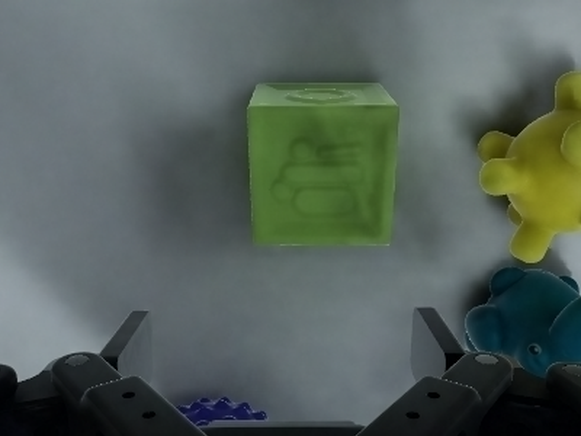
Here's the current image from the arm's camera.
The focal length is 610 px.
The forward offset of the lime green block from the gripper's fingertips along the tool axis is 0.045m.
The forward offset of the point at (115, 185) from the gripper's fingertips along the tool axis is 0.101m.
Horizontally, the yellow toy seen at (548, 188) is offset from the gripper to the right.
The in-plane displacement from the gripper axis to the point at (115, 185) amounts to 0.079m left and 0.031m up.
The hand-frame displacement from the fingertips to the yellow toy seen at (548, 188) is 0.102m right, 0.037m up and 0.051m forward.
